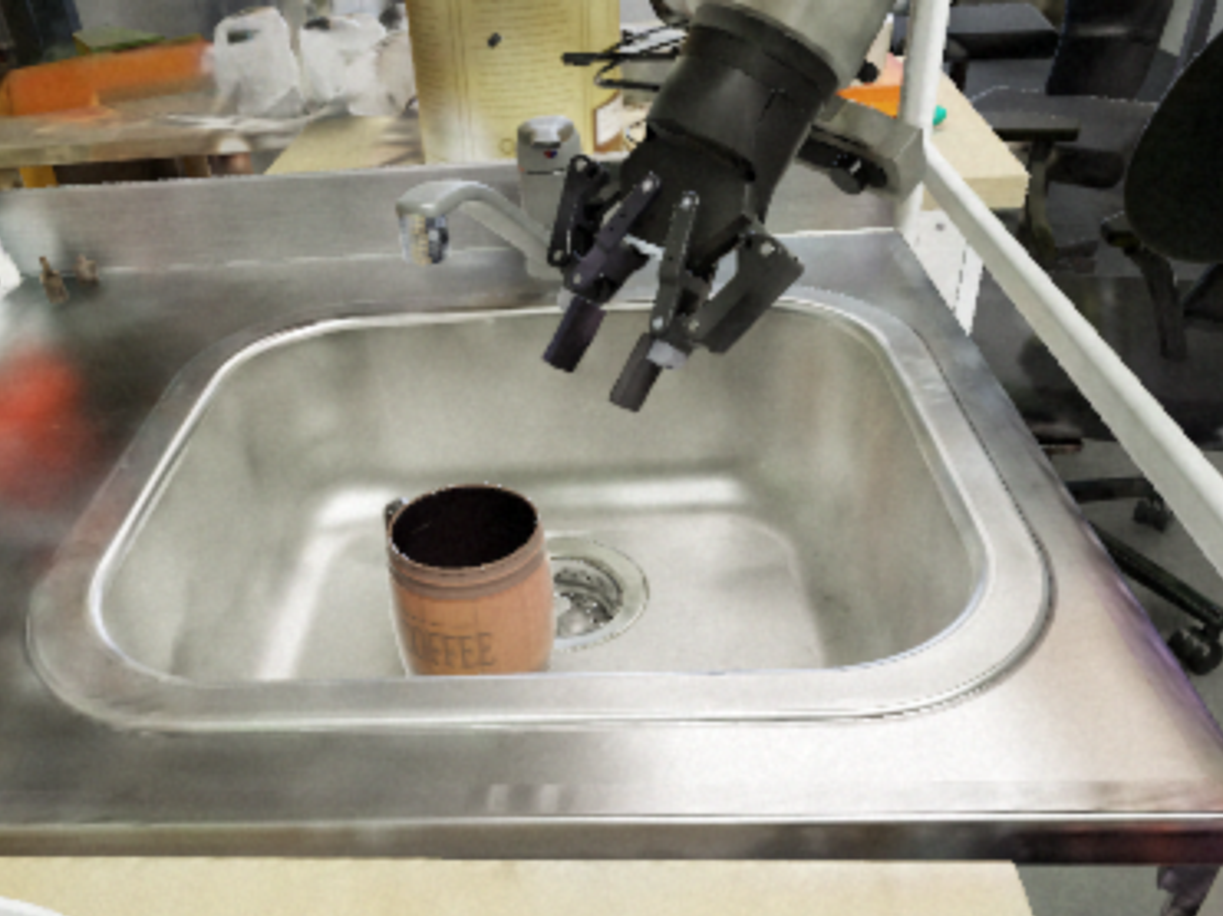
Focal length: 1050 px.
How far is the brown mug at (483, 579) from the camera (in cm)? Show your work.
True size ≈ 9.0 cm
Edge pixels: (389, 585), (553, 576)
Size in the image = √((553 − 389)² + (585 − 576)²) = 164 px
Depth = focal length × true size / size in the image = 1050 × 9.0 / 164 = 57.6 cm
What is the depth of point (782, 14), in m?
0.454
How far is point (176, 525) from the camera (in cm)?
57.5
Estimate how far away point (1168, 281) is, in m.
1.411
